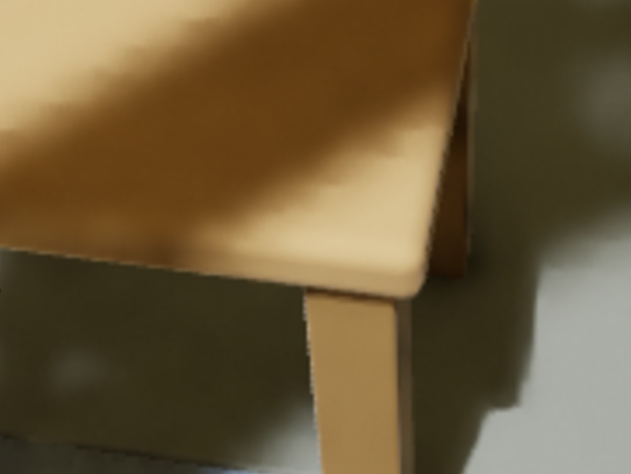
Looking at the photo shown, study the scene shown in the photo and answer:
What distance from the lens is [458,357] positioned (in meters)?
0.884

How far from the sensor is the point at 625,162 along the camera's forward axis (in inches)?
37.18

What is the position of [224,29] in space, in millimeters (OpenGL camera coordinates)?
(-29, 68, -626)

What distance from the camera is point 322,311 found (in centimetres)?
61.9

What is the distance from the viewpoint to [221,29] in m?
0.626

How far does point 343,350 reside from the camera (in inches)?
25.00

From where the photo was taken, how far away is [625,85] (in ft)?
3.191

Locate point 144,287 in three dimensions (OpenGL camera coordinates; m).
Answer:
(-0.081, -0.024, -0.915)

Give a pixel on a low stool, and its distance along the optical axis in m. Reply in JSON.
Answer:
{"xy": [8, 36], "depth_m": 0.629}

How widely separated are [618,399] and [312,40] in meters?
0.313

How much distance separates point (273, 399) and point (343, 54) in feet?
0.957

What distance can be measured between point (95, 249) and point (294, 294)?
32.0 cm

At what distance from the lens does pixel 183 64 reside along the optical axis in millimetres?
618

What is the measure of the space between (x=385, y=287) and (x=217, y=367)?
315mm

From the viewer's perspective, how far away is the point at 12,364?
893 mm
